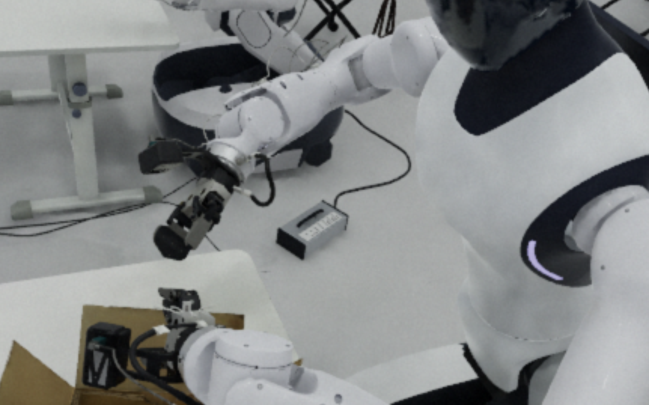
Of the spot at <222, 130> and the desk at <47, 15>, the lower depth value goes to the spot at <222, 130>.
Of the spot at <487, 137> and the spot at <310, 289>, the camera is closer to the spot at <487, 137>.
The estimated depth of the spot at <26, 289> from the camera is 1.30 m.
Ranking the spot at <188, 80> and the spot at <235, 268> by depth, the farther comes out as the spot at <188, 80>.
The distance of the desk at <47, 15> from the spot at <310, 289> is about 1.17 m.
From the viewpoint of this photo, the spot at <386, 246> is 2.56 m away.
